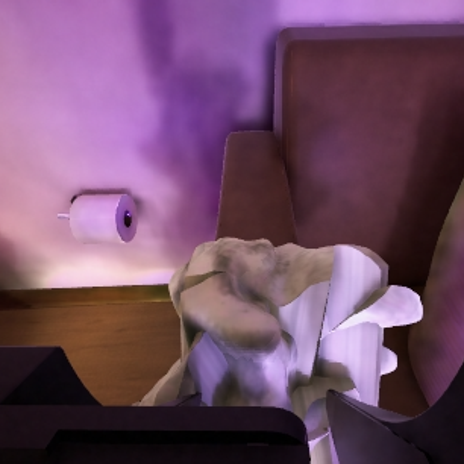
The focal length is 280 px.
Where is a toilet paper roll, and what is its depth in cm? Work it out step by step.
Location: (100, 228)
Edge pixels: (103, 194), (103, 242)
Apparent span = 242 − 194 = 48 px
True span ≈ 11.2 cm
Distance from the camera = focal length × true span ÷ apparent span = 280 × 11.2 ÷ 48 = 65.3 cm
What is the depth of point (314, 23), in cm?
48.1
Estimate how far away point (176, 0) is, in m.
0.45
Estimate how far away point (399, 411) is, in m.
0.40
